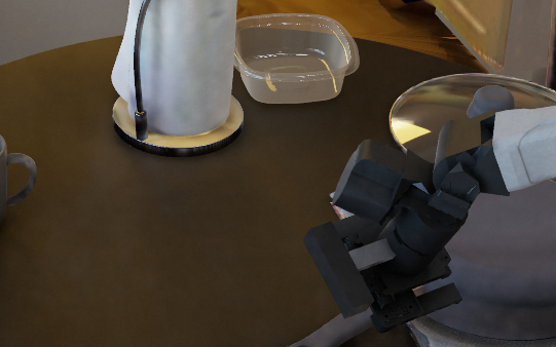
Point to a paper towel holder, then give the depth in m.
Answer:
(211,141), 2.099 m

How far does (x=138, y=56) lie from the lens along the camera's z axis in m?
2.037

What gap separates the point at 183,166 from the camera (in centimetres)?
207.8

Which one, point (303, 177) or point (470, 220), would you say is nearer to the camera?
point (470, 220)

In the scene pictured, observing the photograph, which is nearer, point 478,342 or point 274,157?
point 478,342

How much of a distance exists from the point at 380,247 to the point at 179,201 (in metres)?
0.458

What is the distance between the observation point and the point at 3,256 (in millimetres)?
1914

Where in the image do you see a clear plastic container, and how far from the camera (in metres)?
[271, 71], 2.271 metres

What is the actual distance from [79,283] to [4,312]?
0.095m

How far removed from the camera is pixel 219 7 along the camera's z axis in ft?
6.611

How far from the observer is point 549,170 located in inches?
59.48

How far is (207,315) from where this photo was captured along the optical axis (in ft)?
6.038

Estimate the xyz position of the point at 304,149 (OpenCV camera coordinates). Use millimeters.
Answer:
(34, -31, 2120)

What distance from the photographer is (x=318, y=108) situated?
2202mm

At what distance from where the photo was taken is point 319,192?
2.043m

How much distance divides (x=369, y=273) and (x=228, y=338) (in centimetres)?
23.6

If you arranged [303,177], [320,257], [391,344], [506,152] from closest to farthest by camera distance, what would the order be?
1. [506,152]
2. [320,257]
3. [391,344]
4. [303,177]

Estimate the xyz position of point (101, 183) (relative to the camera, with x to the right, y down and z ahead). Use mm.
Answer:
(-219, 12, 2041)

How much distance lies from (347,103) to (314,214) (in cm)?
25.9
